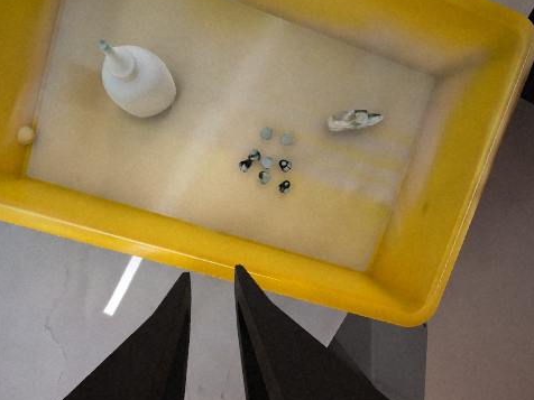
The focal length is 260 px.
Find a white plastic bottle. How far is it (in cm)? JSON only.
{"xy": [137, 91], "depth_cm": 17.1}
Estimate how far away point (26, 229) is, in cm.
23.3
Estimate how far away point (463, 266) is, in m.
1.113
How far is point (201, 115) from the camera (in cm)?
23.2
